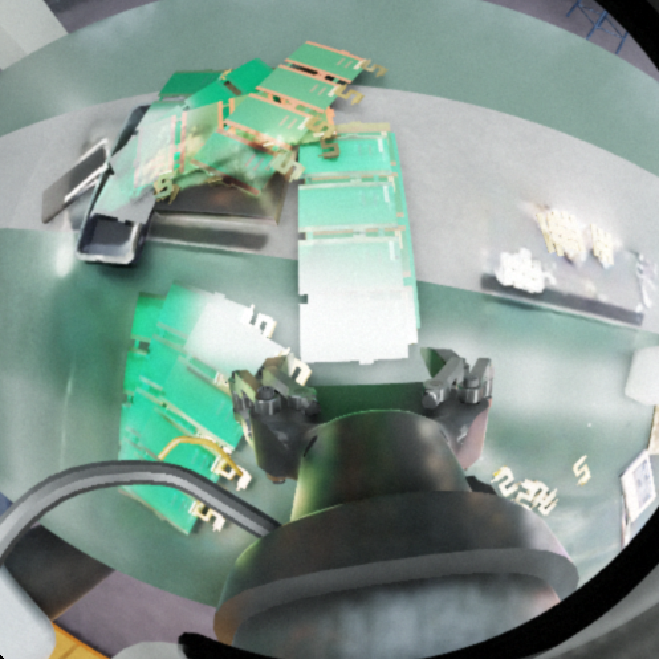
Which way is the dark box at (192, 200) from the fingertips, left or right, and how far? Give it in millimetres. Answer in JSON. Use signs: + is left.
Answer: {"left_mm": 142}
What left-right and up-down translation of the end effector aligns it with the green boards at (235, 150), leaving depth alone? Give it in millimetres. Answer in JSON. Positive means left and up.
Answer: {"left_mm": 105, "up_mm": 164}
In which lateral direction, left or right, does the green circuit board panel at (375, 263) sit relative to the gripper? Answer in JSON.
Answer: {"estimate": "right"}
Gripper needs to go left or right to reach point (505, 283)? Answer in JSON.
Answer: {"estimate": "right"}
